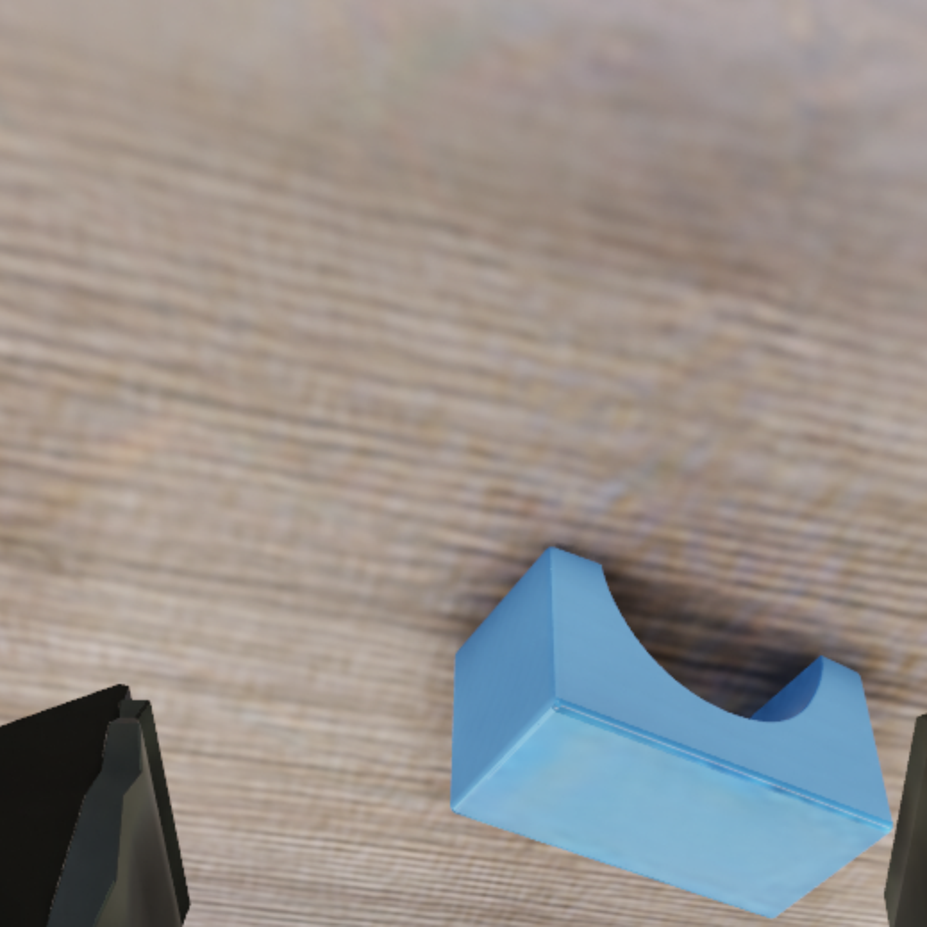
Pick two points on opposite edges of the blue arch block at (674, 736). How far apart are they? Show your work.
Physical size ≈ 6.8 cm
Edge pixels: (455, 663), (889, 808)
Apparent size = √((889 - 455)² + (808 - 663)²) = 458 px
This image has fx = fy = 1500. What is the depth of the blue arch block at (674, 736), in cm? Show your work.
Distance = focal length × physical size / apparent size = 1500 × 6.8 / 458 = 22.3 cm
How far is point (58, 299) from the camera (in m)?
0.194
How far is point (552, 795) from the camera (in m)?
0.214
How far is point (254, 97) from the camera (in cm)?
17.4
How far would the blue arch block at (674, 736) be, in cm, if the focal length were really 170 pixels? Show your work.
Distance = focal length × physical size / apparent size = 170 × 6.8 / 458 = 2.5 cm
